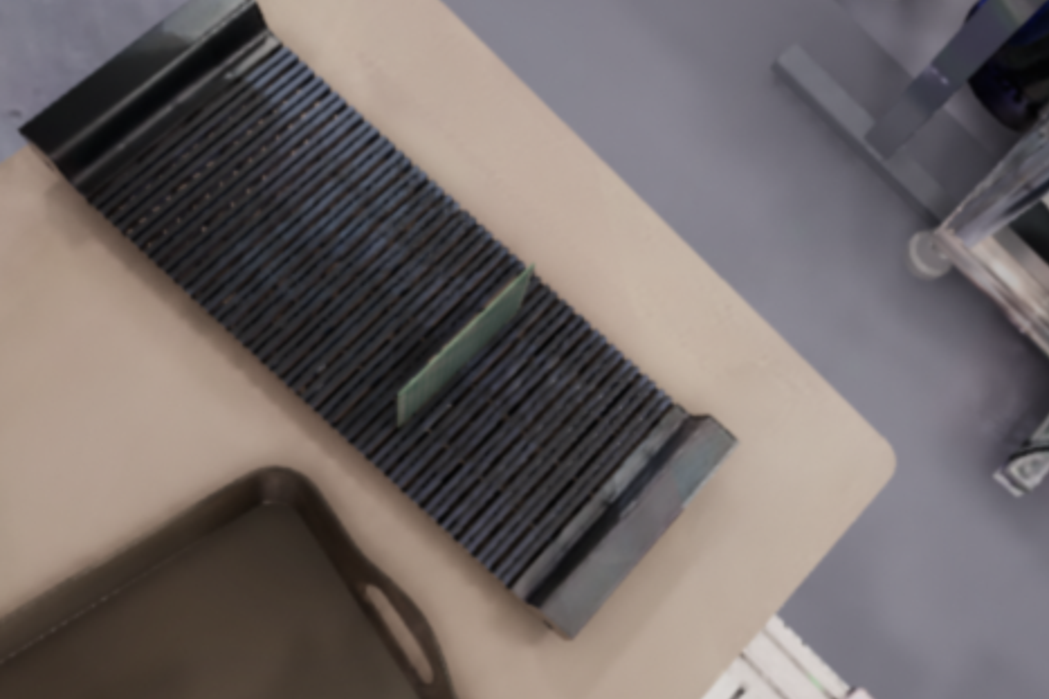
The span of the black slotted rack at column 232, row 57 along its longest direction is 48.0 cm.
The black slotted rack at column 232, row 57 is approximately 18.0 cm in width.
